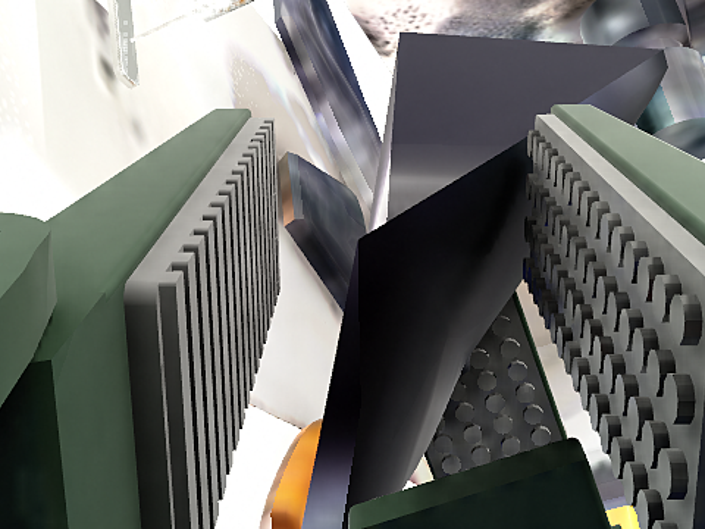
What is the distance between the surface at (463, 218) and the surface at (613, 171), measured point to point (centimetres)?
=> About 2.7 cm.
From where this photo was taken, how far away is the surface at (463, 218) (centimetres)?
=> About 11.6 cm.
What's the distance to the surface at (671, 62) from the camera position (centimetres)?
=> About 23.2 cm.
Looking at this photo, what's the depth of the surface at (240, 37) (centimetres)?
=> About 37.5 cm.
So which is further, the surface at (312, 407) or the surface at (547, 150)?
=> The surface at (312, 407).
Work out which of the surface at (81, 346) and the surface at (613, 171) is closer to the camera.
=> The surface at (81, 346).
